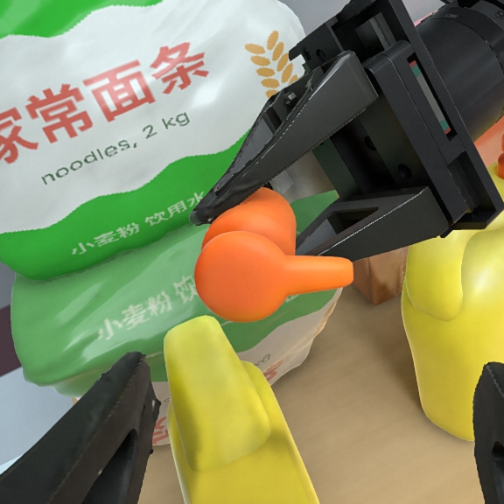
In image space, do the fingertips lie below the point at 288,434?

No.

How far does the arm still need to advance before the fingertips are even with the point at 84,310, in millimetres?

169 millimetres.

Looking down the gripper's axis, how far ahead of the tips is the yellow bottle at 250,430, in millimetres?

65 millimetres.

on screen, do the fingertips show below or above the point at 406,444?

Above.

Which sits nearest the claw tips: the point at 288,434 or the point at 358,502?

The point at 288,434.

